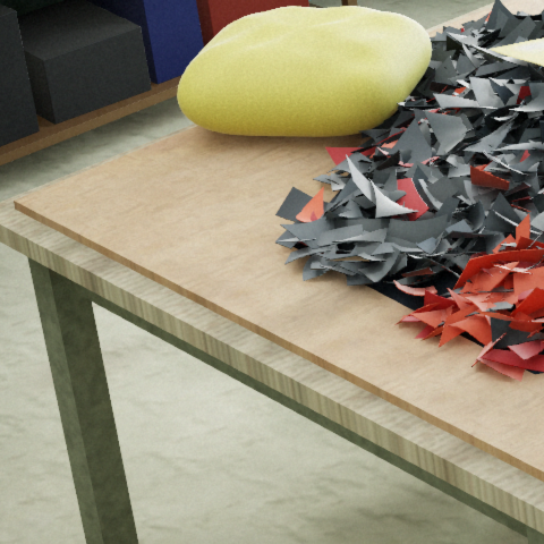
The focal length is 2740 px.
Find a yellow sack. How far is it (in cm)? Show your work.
Position in the image: (362, 54)
Endpoints: (185, 71), (425, 71)
Size in the image = 425 - 185 = 240 px
True size: about 42.6 cm
Depth = focal length * true size / size in the image = 2740 * 42.6 / 240 = 486.4 cm
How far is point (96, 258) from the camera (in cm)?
455.3
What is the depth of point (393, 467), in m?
5.276
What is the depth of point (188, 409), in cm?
558.8
